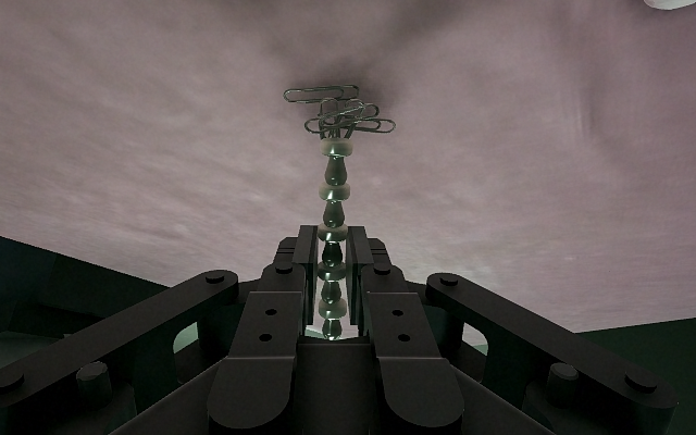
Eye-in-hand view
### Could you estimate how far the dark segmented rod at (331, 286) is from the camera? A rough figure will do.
6in.

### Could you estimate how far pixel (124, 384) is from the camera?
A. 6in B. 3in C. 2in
B

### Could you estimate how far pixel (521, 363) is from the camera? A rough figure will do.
4in.

